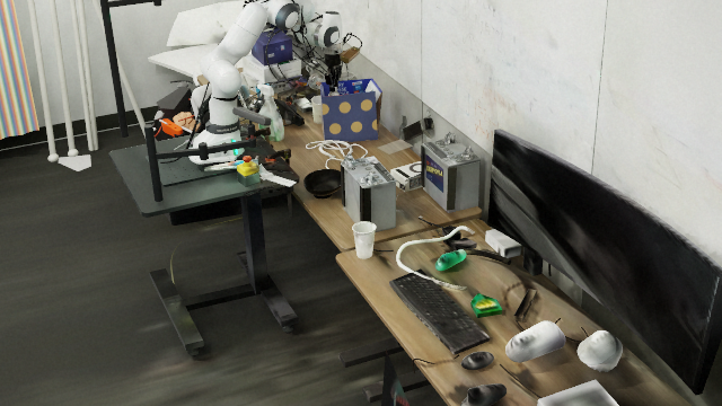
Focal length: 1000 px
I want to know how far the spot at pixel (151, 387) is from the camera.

3.96 metres

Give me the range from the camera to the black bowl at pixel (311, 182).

4.08 metres

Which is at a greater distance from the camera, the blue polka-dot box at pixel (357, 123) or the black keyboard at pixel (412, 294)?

the blue polka-dot box

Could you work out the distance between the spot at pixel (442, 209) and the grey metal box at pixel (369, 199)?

0.37 metres

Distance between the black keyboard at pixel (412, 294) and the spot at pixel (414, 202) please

0.69 metres

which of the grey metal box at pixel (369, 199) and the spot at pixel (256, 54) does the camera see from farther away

the spot at pixel (256, 54)

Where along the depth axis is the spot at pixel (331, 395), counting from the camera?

3.88 metres

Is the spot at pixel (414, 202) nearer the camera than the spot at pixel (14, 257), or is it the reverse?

the spot at pixel (414, 202)

